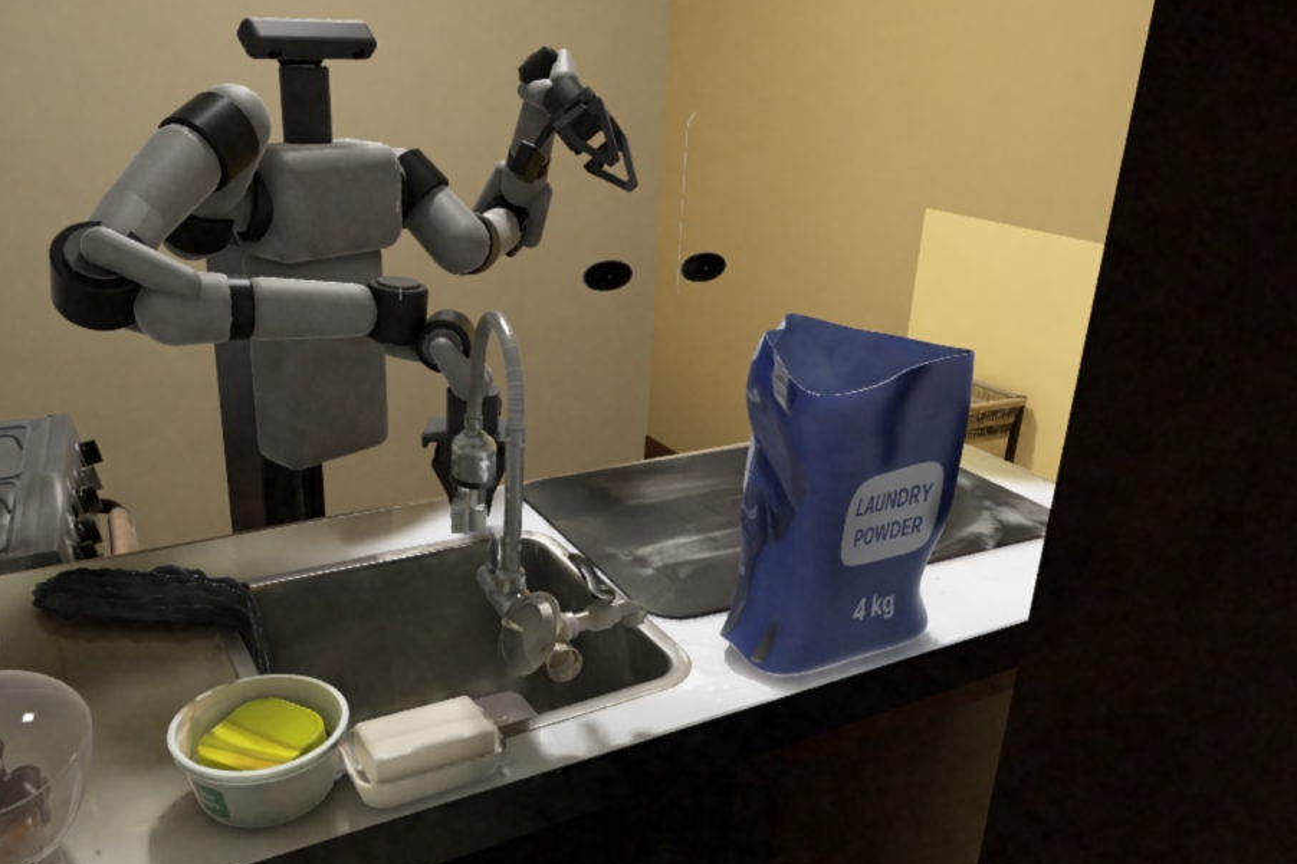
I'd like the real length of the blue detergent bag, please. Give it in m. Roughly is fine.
Approximately 0.32 metres

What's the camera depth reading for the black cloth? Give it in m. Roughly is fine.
Approximately 1.07 metres

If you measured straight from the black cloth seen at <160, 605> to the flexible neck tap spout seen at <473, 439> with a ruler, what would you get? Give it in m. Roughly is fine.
Approximately 0.34 metres

